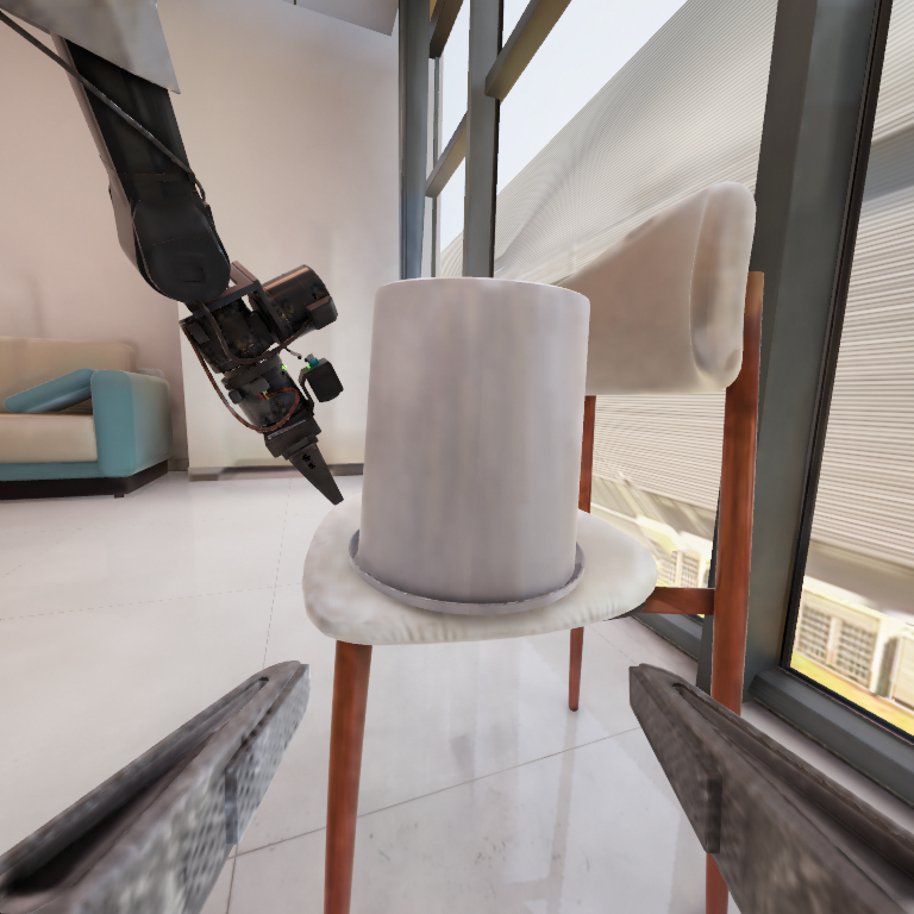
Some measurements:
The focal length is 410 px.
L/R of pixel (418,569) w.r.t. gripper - Left
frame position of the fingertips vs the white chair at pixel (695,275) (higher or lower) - Lower
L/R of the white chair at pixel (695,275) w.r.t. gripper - Right
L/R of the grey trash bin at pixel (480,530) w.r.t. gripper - Right
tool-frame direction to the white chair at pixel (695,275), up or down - Up
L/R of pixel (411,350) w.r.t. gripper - Left
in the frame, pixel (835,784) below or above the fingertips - Below
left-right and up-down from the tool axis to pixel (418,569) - 3.4 centimeters left, 4.5 centimeters down
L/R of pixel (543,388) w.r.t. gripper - Right
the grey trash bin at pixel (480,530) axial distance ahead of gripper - 21.3 centimeters
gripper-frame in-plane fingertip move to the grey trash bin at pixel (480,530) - 1.3 centimeters right, 1.2 centimeters down
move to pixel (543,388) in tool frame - 5.8 centimeters right, 9.1 centimeters up, 21.1 centimeters forward
